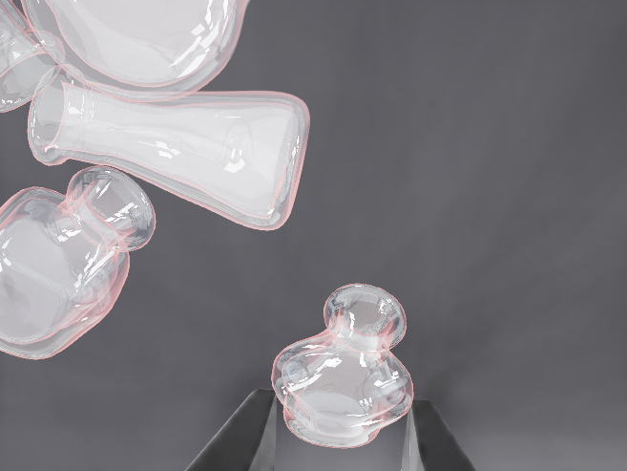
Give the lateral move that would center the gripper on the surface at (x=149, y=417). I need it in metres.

left 0.030 metres

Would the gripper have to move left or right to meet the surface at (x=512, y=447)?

right

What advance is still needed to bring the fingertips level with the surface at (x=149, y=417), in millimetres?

6 millimetres

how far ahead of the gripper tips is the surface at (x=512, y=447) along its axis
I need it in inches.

0.2 inches

